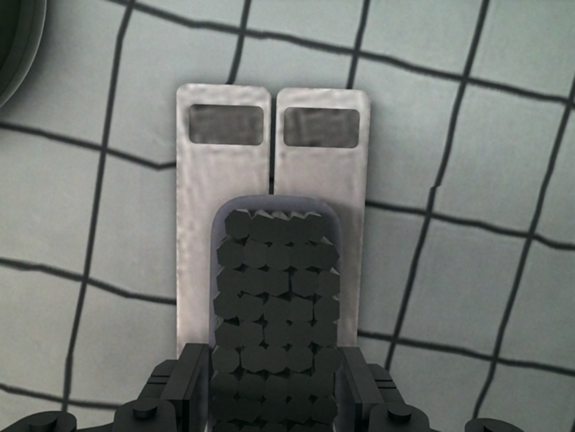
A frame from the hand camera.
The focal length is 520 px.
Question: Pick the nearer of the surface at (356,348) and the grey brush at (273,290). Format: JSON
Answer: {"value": "grey brush at (273,290)"}

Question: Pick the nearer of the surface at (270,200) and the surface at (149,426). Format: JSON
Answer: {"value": "surface at (149,426)"}

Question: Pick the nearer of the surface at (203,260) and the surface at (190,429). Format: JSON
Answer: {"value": "surface at (190,429)"}

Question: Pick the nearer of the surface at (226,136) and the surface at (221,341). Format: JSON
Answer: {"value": "surface at (221,341)"}

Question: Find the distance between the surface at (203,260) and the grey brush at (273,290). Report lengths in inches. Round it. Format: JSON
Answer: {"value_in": 2}

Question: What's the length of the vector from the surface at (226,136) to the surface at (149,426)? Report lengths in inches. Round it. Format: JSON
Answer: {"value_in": 3}

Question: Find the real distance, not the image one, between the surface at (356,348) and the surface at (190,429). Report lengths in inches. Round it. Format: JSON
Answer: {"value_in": 2}

